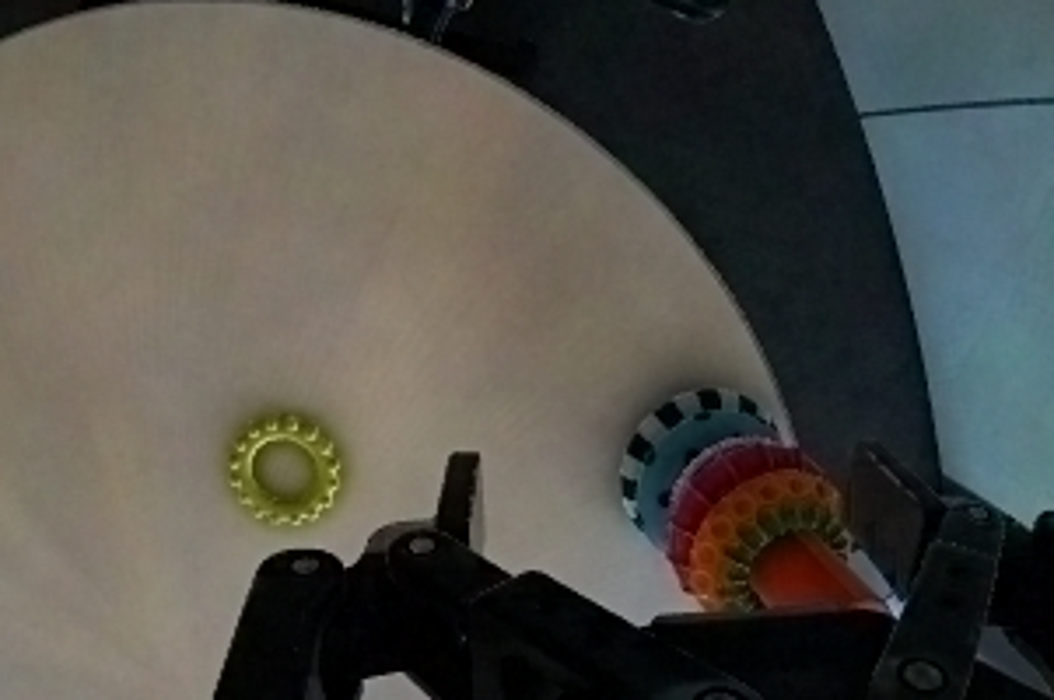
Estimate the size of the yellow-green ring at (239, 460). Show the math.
Actual size ≈ 6.3 cm
Edges: (245, 430), (321, 507)
Size in pixels = sqrt((321 - 245)^2 + (507 - 430)^2) = 108 px
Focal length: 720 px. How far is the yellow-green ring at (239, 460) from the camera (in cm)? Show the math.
Distance from the camera = focal length * actual size / size in pixels = 720 * 6.3 / 108 = 42.0 cm
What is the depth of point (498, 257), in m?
0.39
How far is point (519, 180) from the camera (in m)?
0.38
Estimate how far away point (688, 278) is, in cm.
40.2
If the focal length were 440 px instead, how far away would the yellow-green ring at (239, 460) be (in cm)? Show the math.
Distance from the camera = focal length * actual size / size in pixels = 440 * 6.3 / 108 = 25.7 cm
